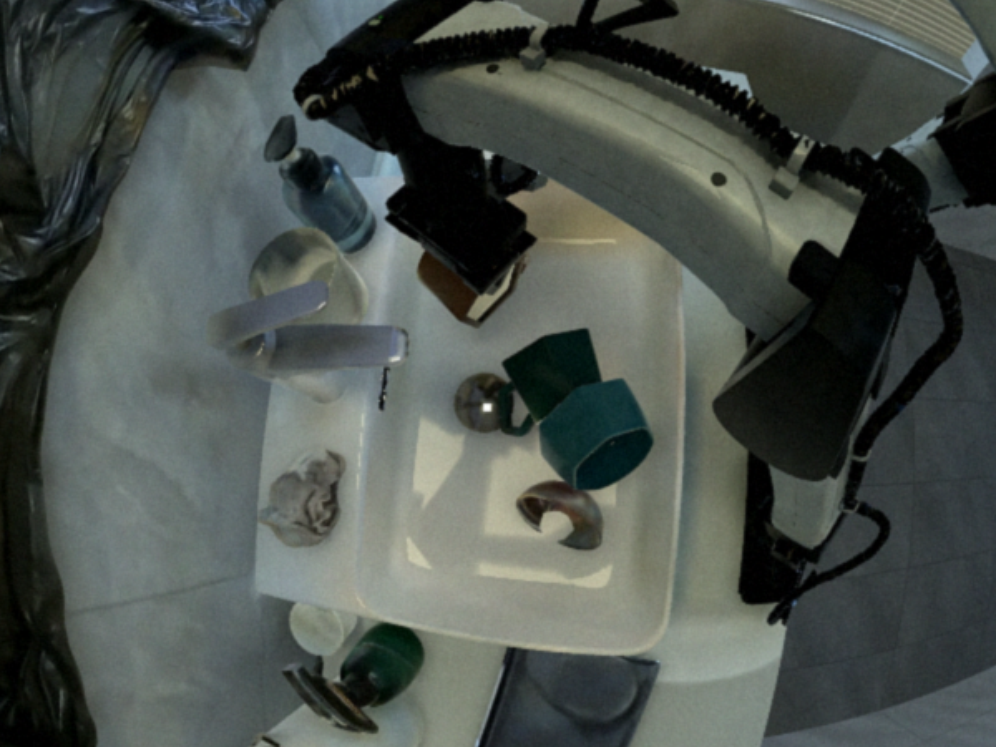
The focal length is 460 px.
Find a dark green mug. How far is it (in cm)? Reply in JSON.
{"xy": [538, 362], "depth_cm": 43.4}
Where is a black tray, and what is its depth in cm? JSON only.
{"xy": [535, 717], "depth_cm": 44.7}
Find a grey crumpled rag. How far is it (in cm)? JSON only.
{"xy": [299, 513], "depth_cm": 38.2}
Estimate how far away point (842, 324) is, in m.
0.099
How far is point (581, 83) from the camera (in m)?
0.134
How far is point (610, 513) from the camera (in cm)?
47.0
